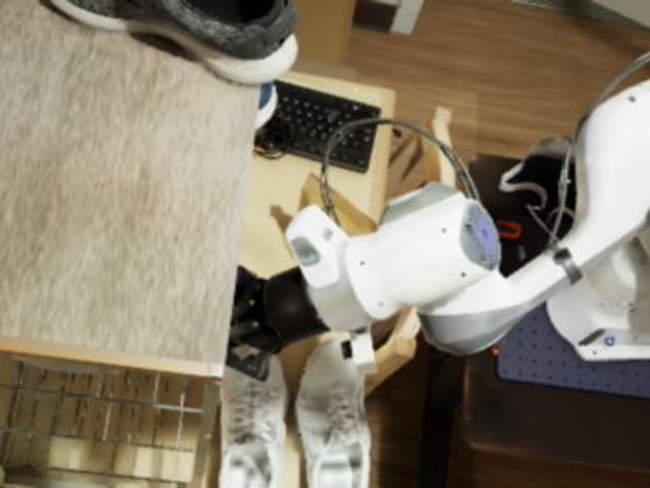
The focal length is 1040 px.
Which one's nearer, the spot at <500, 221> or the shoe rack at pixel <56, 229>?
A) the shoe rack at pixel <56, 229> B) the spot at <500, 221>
A)
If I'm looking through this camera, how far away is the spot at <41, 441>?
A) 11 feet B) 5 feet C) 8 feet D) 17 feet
B)
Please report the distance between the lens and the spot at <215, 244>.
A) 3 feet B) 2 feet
A)
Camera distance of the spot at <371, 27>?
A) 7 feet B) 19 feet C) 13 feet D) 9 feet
D)
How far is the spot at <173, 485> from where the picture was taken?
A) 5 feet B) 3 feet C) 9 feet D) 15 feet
A)
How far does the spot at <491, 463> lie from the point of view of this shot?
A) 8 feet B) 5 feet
A)
